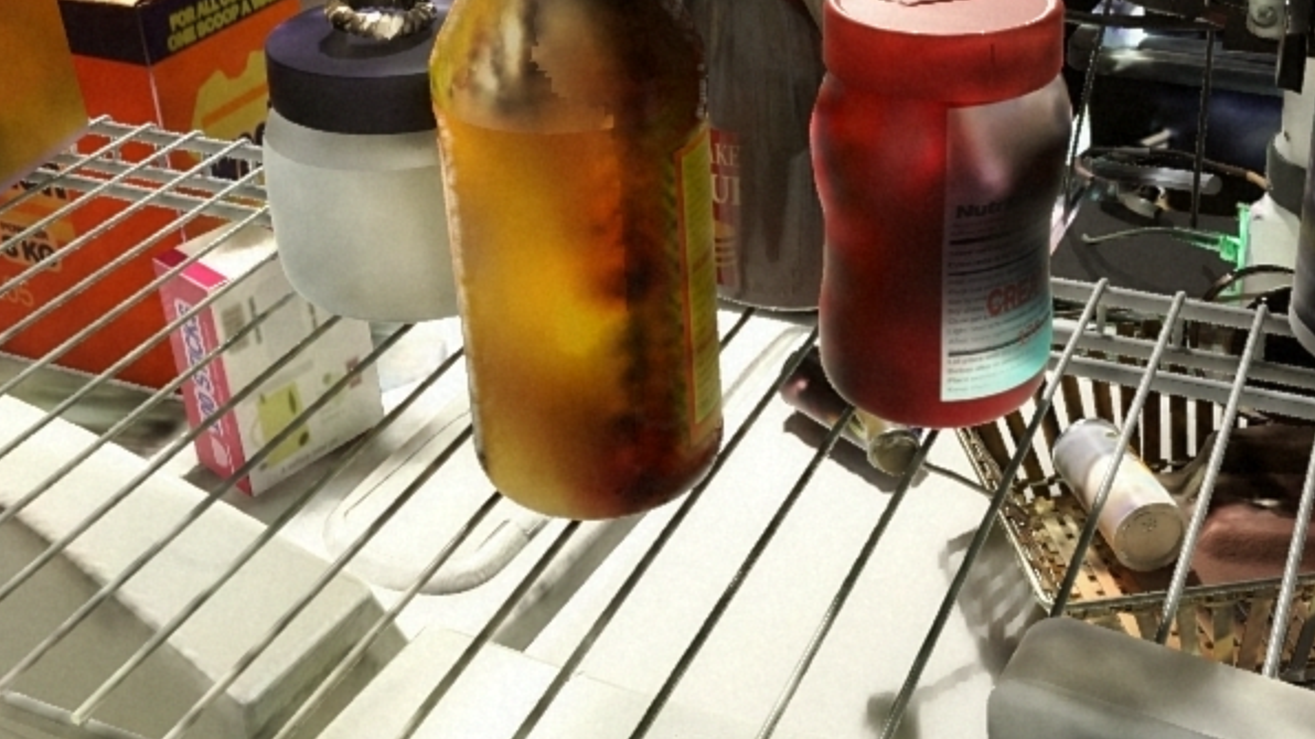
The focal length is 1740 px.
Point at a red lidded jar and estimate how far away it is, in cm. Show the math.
Location: (918, 201)
Edges: (825, 250), (1049, 250)
Apparent span = 1049 - 825 = 224 px
Physical span ≈ 6.1 cm
Distance from the camera = focal length × physical span / apparent span = 1740 × 6.1 / 224 = 47.4 cm
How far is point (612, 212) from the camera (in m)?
0.418
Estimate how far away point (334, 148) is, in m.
0.551
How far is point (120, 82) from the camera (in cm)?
105.2
